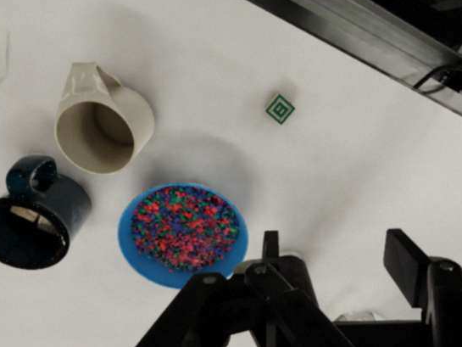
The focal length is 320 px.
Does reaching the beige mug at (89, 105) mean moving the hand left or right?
left
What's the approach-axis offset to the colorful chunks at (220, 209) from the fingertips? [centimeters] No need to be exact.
27
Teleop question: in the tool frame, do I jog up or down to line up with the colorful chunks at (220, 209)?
down
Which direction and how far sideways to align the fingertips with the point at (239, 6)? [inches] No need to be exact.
left: 3
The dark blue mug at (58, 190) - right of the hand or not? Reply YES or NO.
NO
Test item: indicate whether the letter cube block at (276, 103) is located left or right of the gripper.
left
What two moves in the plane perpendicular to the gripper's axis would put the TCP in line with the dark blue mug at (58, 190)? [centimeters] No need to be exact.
left: 31 and down: 4
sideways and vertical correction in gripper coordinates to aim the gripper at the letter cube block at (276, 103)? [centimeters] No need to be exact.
left: 2 and up: 6
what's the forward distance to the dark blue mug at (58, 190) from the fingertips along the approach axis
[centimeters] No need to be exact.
25
